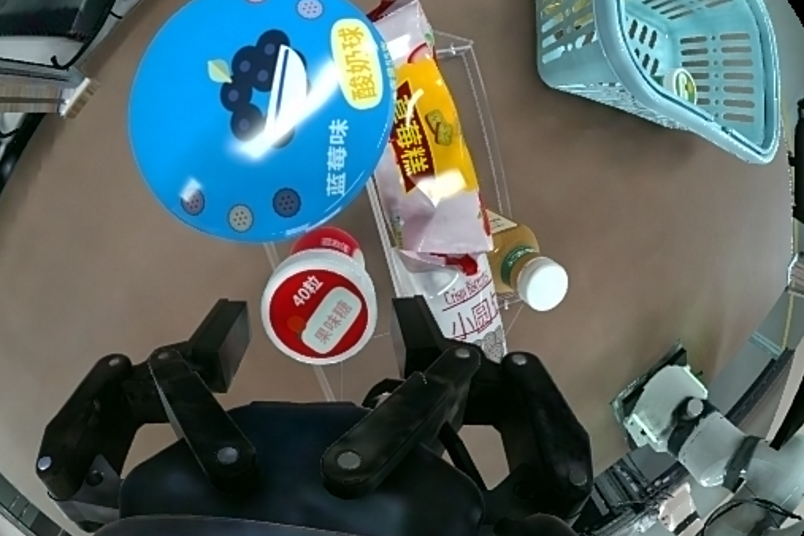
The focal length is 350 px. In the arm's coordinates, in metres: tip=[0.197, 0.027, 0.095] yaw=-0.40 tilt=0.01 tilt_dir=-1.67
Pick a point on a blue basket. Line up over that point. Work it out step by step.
Blue basket: pixel (611, 18)
Spot straight below the gripper: (327, 264)
Gap right in the image ~ 0.202 m
Gap up in the image ~ 0.191 m
Image right, in the arm's axes = (cos(yaw), sin(yaw)) = (cos(-0.40), sin(-0.40)) = (0.921, -0.389)
Image up, in the arm's axes = (-sin(yaw), cos(yaw)) = (0.389, 0.921)
Move = gap right * image right + gap up * image up = 0.202 * (0.921, -0.389) + 0.191 * (0.389, 0.921) = (0.260, 0.097) m
Goal = tip + move = (0.197, 0.027) + (0.260, 0.097) = (0.457, 0.124) m
Distance to move = sqrt(0.260**2 + 0.097**2) = 0.278 m
Lined up before the move (within 0.02 m)? 0.278 >= 0.02, so no
